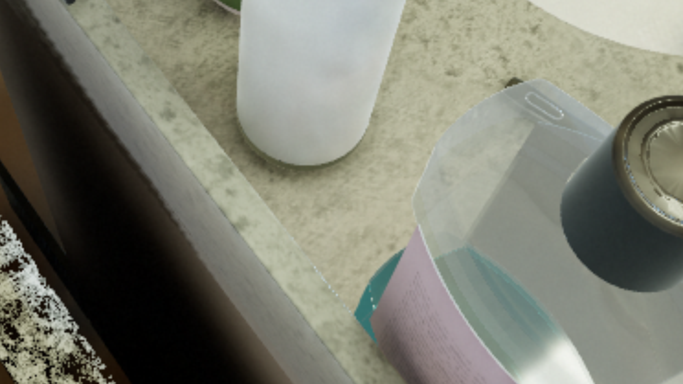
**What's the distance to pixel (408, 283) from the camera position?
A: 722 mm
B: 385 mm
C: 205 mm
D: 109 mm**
B: 385 mm

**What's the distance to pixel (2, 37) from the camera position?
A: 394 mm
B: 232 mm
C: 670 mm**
C: 670 mm

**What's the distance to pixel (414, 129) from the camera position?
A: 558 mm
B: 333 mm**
A: 558 mm

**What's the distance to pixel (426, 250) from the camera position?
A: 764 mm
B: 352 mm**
B: 352 mm

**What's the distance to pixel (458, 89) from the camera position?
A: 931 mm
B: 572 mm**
B: 572 mm

